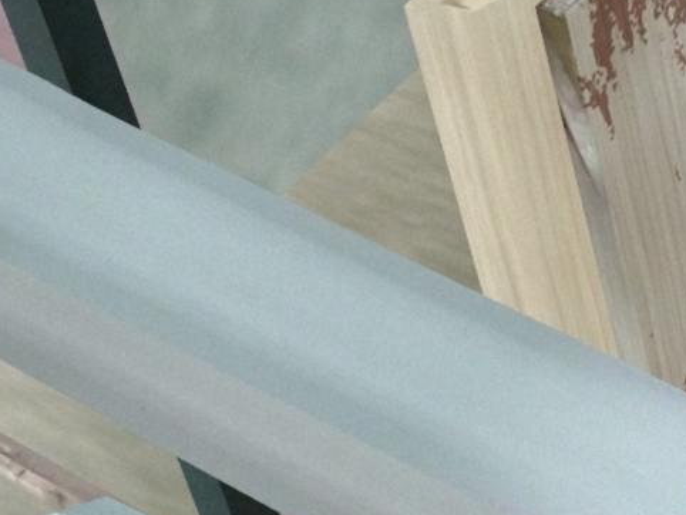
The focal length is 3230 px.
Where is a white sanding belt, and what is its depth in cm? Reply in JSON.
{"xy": [120, 299], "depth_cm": 156.5}
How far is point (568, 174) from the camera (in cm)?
228.3
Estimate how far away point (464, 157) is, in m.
2.30
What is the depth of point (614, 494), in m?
1.40
